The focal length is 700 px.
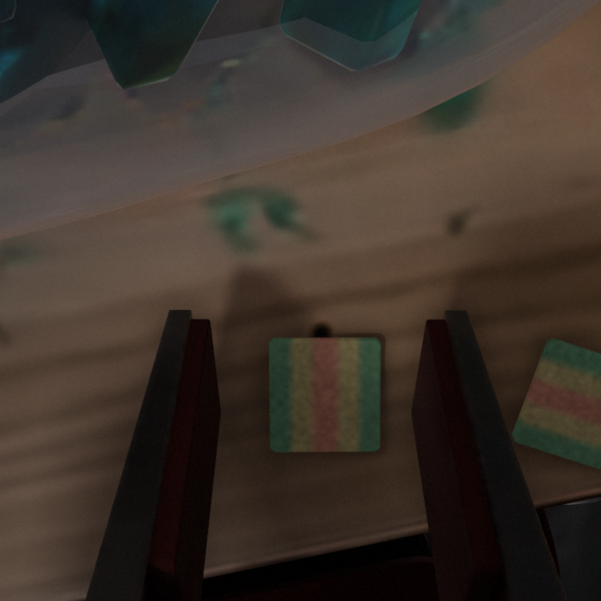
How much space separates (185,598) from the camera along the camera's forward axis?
8.6 centimetres

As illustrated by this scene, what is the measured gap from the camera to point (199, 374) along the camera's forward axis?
0.101 meters

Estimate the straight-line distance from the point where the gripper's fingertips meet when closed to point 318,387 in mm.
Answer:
13

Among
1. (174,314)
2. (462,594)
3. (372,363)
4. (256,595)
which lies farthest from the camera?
(256,595)

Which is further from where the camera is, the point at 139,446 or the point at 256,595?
the point at 256,595

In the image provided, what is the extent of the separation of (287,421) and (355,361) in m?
0.017

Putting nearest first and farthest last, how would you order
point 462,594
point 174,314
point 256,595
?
point 462,594, point 174,314, point 256,595

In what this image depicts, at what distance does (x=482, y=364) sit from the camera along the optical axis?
4.00 inches

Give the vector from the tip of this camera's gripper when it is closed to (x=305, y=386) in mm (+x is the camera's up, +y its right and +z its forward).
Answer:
(-5, -2, 12)

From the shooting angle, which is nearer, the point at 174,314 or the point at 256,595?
the point at 174,314

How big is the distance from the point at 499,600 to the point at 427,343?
0.040m

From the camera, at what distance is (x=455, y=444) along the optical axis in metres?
0.092

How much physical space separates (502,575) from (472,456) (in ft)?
0.051

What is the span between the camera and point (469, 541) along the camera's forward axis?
3.22 inches

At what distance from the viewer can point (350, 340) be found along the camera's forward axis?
0.426 feet

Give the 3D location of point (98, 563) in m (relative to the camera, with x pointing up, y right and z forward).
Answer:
(-0.029, -0.023, 0.079)

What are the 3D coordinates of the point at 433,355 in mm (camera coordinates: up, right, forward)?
(-8, 20, 104)

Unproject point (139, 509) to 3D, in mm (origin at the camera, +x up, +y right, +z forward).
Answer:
(-25, -19, 84)

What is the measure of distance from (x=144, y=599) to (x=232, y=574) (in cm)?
72.8

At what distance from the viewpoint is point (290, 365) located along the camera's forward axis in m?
0.130

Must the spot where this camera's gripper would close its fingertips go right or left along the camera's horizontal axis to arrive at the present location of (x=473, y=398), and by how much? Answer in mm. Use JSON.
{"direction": "right", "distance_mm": 21}

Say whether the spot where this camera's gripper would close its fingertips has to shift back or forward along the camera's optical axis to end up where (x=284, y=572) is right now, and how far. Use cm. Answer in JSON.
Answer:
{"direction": "forward", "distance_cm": 63.7}

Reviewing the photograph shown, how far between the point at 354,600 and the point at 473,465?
0.527 meters

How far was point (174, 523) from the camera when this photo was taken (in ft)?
0.273

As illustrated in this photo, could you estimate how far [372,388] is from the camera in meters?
0.130

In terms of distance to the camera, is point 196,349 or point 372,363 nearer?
point 196,349

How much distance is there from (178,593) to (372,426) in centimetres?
5.6
